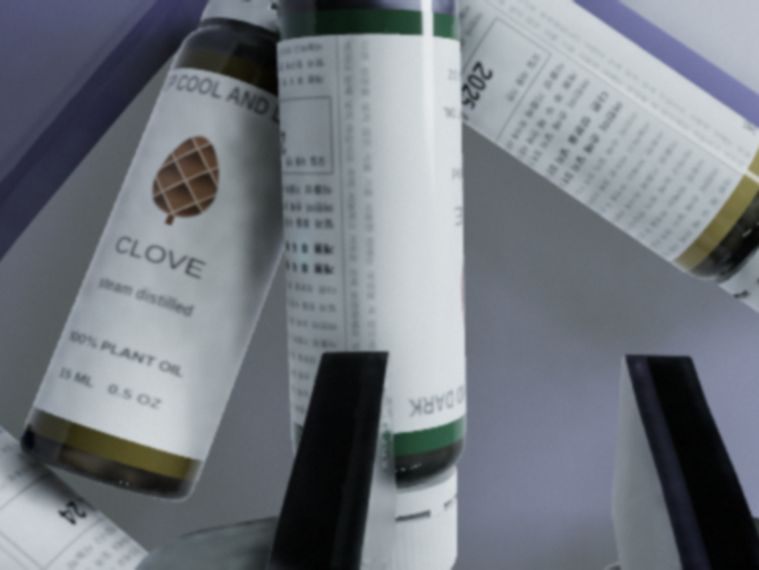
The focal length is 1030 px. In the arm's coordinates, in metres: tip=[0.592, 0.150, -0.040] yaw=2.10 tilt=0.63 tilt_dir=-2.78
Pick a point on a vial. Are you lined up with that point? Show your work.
Vial: pixel (182, 353)
Spot straight below the gripper: (459, 433)
Error right in the picture: about -0.039 m
Error up in the picture: about 0.009 m
Picture right, in the arm's axes = (cos(yaw), sin(yaw)) = (cos(2.10), sin(2.10)) = (-0.505, 0.863)
Picture up, in the arm's axes = (-sin(yaw), cos(yaw)) = (-0.863, -0.505)
Move = error right * picture right + error up * picture up = -0.039 * (-0.505, 0.863) + 0.009 * (-0.863, -0.505) = (0.012, -0.038) m
New position = tip + move = (0.592, 0.150) + (0.012, -0.038) = (0.604, 0.112) m
Length of the move = sqrt(0.012^2 + (-0.038)^2) = 0.040 m
Lined up (within 0.02 m)? 0.040 >= 0.02, so no
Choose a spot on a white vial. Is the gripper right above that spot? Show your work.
White vial: pixel (669, 136)
Spot straight below the gripper: (459, 433)
Error right in the picture: about 0.027 m
Error up in the picture: about 0.040 m
Picture right, in the arm's axes = (cos(yaw), sin(yaw)) = (cos(2.10), sin(2.10)) = (-0.505, 0.863)
Picture up, in the arm's axes = (-sin(yaw), cos(yaw)) = (-0.863, -0.505)
Move = error right * picture right + error up * picture up = 0.027 * (-0.505, 0.863) + 0.040 * (-0.863, -0.505) = (-0.048, 0.003) m
New position = tip + move = (0.592, 0.150) + (-0.048, 0.003) = (0.544, 0.153) m
Length of the move = sqrt((-0.048)^2 + 0.003^2) = 0.048 m
Lined up (within 0.02 m)? 0.048 >= 0.02, so no
